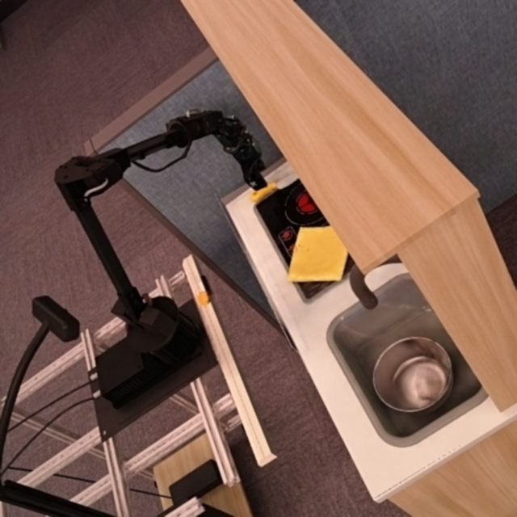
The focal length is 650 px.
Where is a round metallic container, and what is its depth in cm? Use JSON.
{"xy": [426, 366], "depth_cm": 99.9}
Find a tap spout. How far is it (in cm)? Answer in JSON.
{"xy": [356, 279], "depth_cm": 87.6}
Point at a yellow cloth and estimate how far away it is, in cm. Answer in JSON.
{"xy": [325, 252], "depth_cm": 111.7}
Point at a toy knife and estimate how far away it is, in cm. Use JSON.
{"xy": [259, 193], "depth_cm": 126.7}
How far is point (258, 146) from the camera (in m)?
1.19
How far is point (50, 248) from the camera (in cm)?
270.1
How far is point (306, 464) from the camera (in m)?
1.65
